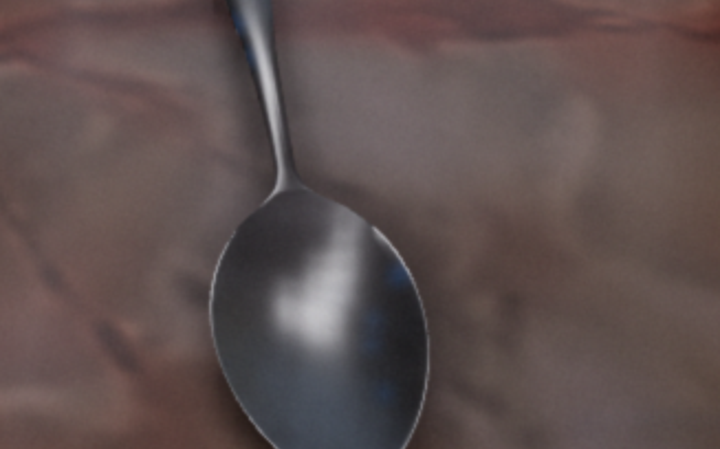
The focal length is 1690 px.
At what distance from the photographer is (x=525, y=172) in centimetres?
37.4

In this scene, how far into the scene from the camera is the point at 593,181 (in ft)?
1.225

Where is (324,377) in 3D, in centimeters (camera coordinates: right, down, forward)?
(-0.7, 3.1, 33.9)

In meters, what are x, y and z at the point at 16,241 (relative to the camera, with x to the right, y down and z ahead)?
(-0.072, 0.004, 0.359)

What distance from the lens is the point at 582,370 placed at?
350 millimetres

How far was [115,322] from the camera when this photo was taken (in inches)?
13.80

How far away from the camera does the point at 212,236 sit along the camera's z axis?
14.24 inches

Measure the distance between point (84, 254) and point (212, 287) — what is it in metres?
0.031

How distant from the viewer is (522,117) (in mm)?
381

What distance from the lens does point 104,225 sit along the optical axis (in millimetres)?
362

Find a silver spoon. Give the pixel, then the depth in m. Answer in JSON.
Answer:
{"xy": [329, 280], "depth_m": 0.354}

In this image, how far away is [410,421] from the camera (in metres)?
0.326
